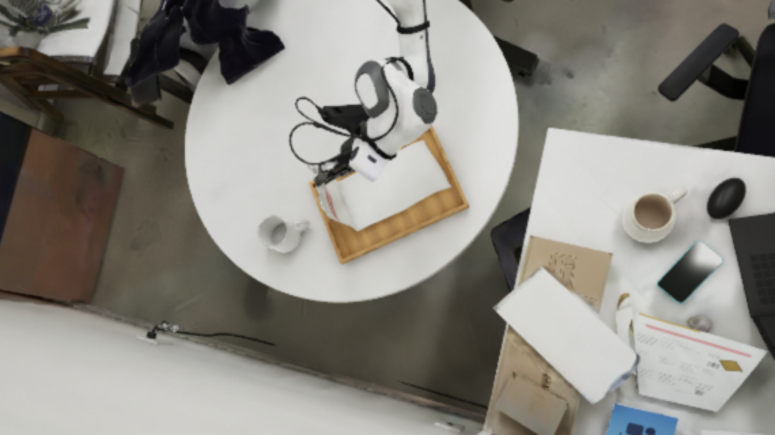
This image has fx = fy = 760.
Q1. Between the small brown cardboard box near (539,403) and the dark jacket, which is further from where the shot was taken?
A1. the dark jacket

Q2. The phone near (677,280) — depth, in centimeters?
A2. roughly 169 centimeters

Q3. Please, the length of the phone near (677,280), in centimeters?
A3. roughly 14 centimeters

